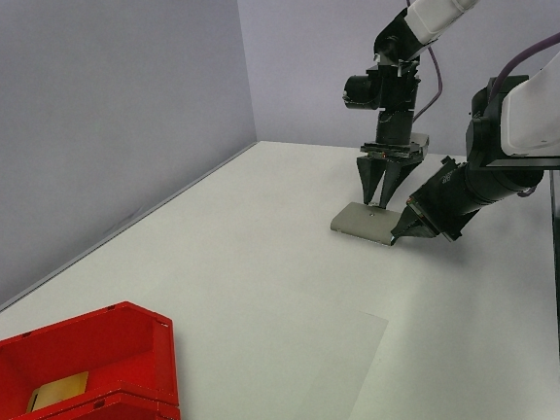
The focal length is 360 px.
> Tell me if the red bin at (130, 337) is beyond 300 mm from the camera.
Yes
> Identify whichever of the card holder at (368, 218) and the point at (295, 182) lies farther from the camera.
The point at (295, 182)
> The point at (279, 349) or the point at (343, 401), farther from camera?
The point at (279, 349)
> What is the depth value of the point at (362, 316)?
Around 448 mm
> How far is the card holder at (368, 218) away from the red bin at (130, 337)?
Around 394 mm
> 940 mm: is the point at (448, 336) farther than that from the camera?
No
> What depth would a depth sensor at the camera report for the point at (386, 216)?
Around 593 mm
